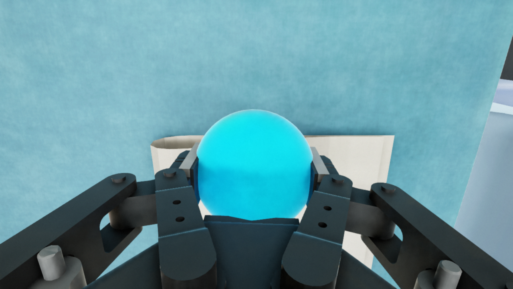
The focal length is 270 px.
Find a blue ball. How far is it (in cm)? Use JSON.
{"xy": [254, 180], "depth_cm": 11.4}
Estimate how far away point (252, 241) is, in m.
0.077
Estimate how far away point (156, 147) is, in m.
0.242
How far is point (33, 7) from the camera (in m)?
0.220
